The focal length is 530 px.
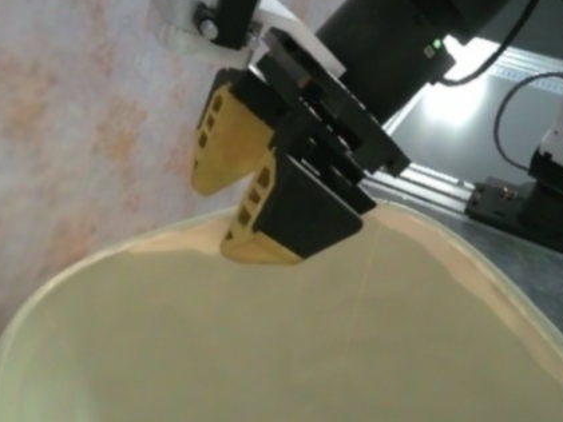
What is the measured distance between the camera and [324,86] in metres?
0.233

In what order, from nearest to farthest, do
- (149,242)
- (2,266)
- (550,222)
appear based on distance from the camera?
(149,242)
(2,266)
(550,222)

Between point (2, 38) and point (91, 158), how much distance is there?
107 millimetres

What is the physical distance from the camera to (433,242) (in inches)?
11.90

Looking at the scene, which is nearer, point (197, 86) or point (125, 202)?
point (125, 202)

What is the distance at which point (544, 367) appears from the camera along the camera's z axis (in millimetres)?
251

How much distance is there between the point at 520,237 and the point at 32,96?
2.146 ft

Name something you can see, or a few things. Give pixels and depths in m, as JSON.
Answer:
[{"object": "pale green bin", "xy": [559, 366], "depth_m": 0.244}]

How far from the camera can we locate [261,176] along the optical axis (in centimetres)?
25.0

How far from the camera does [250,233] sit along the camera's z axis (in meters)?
0.246

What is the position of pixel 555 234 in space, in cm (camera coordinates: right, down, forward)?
(36.2, 3.2, 71.9)

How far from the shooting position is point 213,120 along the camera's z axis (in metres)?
0.308

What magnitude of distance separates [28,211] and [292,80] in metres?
0.196

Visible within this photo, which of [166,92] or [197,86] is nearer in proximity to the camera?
[166,92]

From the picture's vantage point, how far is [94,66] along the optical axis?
343 millimetres

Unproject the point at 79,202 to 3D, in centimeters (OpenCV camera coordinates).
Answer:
(-14.4, -0.6, 37.5)

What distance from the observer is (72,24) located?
317 millimetres

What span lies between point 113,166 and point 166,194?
8.5 centimetres
